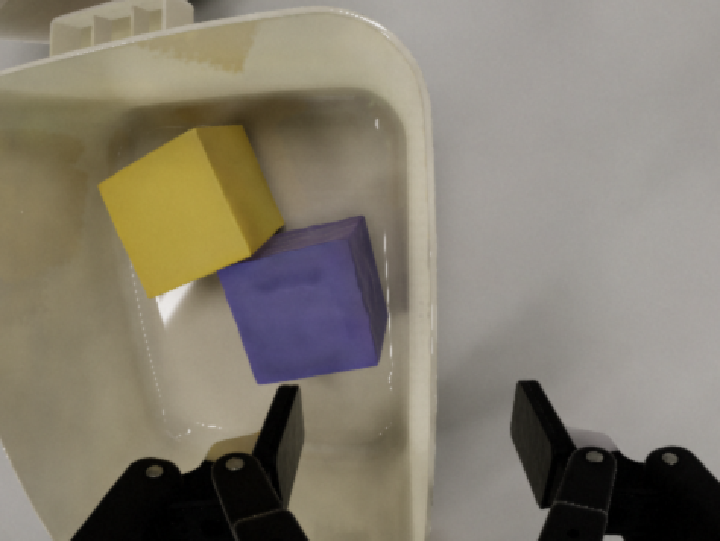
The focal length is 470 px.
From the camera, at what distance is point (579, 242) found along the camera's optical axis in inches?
9.62

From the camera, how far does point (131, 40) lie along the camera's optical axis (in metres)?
0.108

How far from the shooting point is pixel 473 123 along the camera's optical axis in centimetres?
23.2

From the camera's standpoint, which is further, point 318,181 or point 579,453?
point 318,181

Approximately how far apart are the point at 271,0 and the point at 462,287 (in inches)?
7.57

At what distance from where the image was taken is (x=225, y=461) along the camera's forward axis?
100 millimetres

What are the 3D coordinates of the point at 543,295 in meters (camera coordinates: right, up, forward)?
(0.105, -0.015, 0.256)

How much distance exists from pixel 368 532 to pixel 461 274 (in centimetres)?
15.4

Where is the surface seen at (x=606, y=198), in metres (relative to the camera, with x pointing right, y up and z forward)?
(0.138, 0.039, 0.235)

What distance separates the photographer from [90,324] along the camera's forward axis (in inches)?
9.22

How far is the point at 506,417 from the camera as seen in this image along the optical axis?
282 mm

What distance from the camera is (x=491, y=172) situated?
0.239m

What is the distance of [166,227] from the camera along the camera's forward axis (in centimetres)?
19.7

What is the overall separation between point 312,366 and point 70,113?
17.1 centimetres

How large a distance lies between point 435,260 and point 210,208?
0.373 feet

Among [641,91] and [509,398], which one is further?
[509,398]

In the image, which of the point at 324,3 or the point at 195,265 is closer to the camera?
the point at 195,265

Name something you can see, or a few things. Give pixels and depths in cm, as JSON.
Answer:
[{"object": "yellow block", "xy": [169, 221], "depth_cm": 19.6}, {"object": "purple cube", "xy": [321, 289], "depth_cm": 19.9}]
